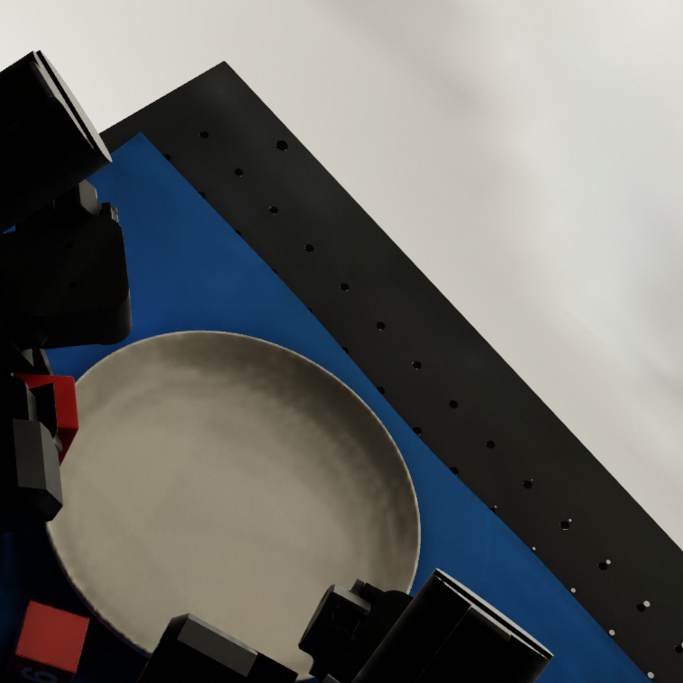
> distance camera the red cube @ (54,662)
[A] 1.38 metres
[B] 0.82 metres
A
> Tell me the distance between the camera and the surface at (419,580).
[A] 0.73 metres
[B] 1.50 metres
[C] 3.10 metres
[D] 0.35 metres
B
> The surface at (327,664) — depth?
[A] 1.95 metres
[B] 5.14 metres
[C] 1.20 metres
[D] 3.17 metres
C
> How far apart are the red cube @ (54,662) and the surface at (5,443) in real space, point to point?
[A] 0.16 metres
[B] 0.25 metres
A
> Find the distance between the surface at (277,432) and the camera.
[A] 2.82 metres
[B] 1.52 metres
B
> I want to know how far the surface at (68,211) is from the surface at (178,393).
[A] 0.23 metres
[B] 0.36 metres
[C] 0.14 metres
A
